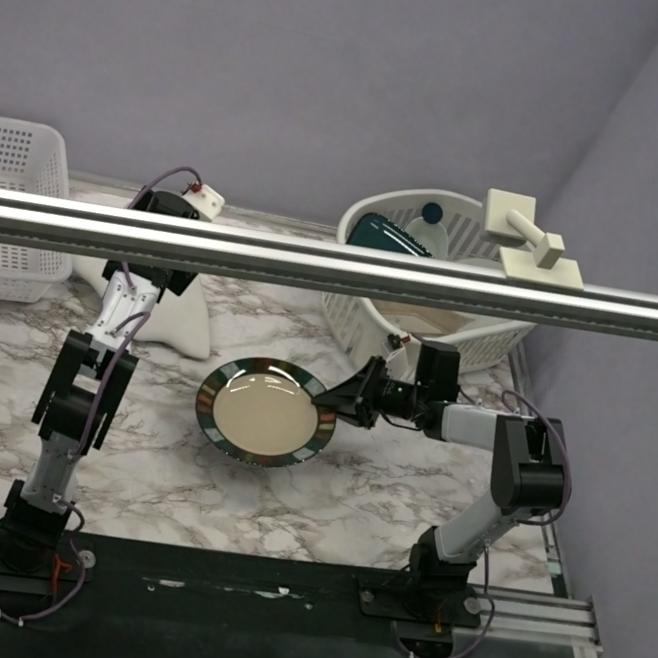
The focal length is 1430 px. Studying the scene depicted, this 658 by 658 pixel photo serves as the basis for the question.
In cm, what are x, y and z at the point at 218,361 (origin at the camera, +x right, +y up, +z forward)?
(-18.3, -5.5, 236.9)

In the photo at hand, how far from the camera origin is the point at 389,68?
7.929ft

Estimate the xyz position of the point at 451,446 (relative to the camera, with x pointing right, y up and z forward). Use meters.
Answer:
(0.210, -0.200, 2.435)

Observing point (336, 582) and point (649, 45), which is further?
point (649, 45)

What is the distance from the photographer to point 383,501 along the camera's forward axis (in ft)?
7.560

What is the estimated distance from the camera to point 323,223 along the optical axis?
2.691 m

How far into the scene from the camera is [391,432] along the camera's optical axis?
94.69 inches

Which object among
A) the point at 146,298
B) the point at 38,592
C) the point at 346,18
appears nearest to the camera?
the point at 146,298

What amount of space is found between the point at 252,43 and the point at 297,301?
459mm

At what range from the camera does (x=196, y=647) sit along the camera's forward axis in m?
2.014

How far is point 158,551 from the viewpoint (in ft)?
6.867

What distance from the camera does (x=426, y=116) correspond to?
8.218 feet

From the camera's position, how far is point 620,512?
2294mm

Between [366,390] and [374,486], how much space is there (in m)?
0.197

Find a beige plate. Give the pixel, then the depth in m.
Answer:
(240, 416), 2.222 m

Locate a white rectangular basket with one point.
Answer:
(43,144)

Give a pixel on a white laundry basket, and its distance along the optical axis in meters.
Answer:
[389,199], 2.537 meters

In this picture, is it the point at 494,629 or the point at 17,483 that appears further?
the point at 494,629

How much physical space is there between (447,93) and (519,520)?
85.2 cm

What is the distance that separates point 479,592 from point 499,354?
477mm
